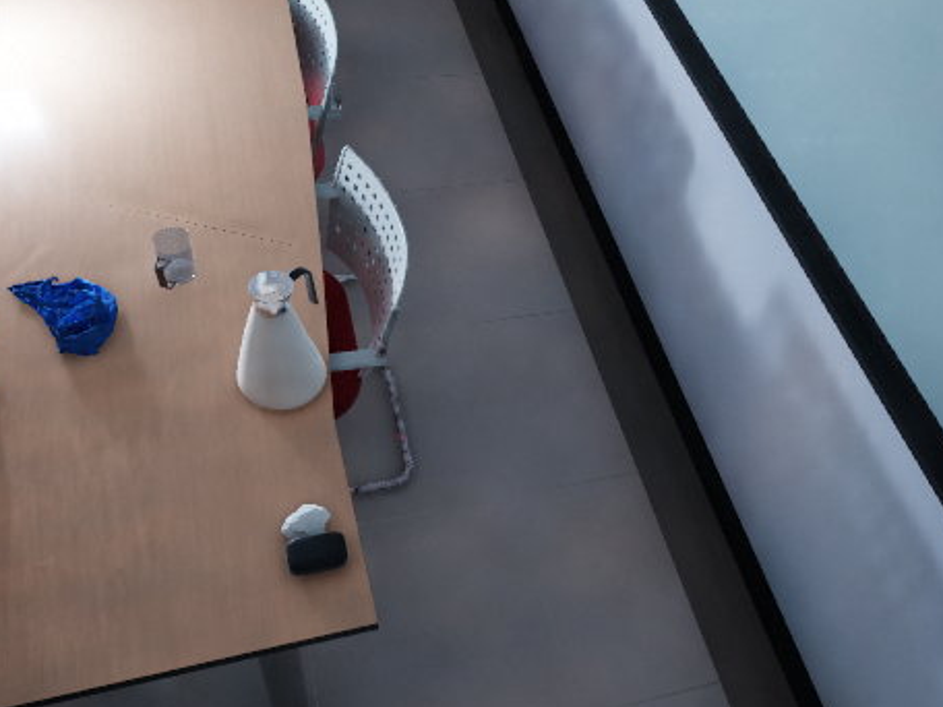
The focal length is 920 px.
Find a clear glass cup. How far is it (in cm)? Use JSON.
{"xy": [183, 271], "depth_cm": 185.1}
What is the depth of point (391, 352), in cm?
276.4
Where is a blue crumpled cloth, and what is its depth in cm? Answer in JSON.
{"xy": [89, 315], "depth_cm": 176.4}
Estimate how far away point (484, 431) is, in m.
2.642
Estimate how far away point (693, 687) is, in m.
2.279
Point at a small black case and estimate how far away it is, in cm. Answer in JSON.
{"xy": [313, 561], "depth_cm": 152.8}
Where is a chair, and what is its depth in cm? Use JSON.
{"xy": [342, 346], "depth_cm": 217.5}
